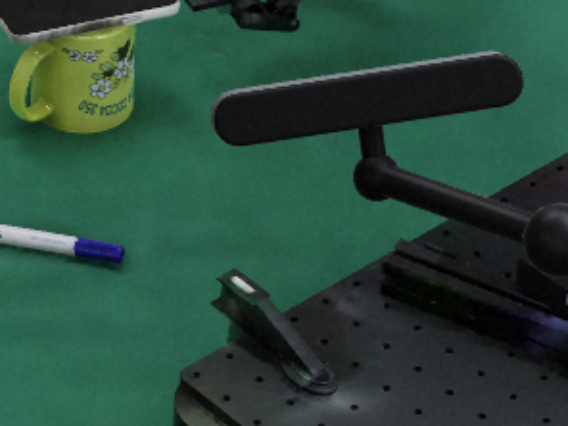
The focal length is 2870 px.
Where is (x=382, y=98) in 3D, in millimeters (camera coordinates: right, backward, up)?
(55, -1604, 64)

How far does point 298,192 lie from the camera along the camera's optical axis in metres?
2.321

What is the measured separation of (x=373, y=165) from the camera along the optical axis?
1613mm

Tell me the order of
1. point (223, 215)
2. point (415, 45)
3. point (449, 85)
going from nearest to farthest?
point (449, 85) → point (223, 215) → point (415, 45)

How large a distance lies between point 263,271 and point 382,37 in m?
0.348

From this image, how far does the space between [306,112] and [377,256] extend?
2.220 feet

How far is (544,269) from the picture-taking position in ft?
5.007

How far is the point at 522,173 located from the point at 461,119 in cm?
8.4

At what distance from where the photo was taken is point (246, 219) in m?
2.291

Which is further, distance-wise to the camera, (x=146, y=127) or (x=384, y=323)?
(x=146, y=127)

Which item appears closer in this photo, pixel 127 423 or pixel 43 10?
pixel 127 423

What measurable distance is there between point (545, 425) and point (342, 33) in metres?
0.681

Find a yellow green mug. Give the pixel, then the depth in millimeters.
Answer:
(98, 81), 2338 millimeters

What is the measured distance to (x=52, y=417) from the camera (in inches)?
82.22

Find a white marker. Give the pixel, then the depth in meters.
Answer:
(54,242), 2.233 meters

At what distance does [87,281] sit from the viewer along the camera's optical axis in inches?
87.18

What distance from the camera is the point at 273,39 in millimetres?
2494

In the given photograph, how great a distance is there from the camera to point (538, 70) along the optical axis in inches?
97.82

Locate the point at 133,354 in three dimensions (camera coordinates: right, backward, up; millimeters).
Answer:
(-113, -2154, -106)
